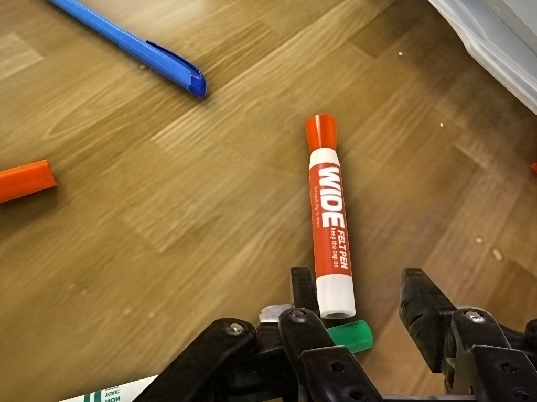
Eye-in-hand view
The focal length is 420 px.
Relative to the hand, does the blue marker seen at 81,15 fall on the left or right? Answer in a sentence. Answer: That's left.
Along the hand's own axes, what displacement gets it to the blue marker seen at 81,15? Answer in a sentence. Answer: Shift 14.9 centimeters to the left, 12.3 centimeters up and 12.2 centimeters forward.
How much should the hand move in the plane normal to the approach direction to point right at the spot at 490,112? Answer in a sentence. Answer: The in-plane displacement from the gripper axis to the spot at 490,112 amounts to 13.1 centimeters to the right and 6.3 centimeters up.
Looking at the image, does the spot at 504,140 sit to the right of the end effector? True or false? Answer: True
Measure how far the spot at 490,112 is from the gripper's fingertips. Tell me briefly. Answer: My estimate: 21.8 centimeters.
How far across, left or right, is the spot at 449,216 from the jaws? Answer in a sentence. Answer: That's 7.7 centimeters to the right.
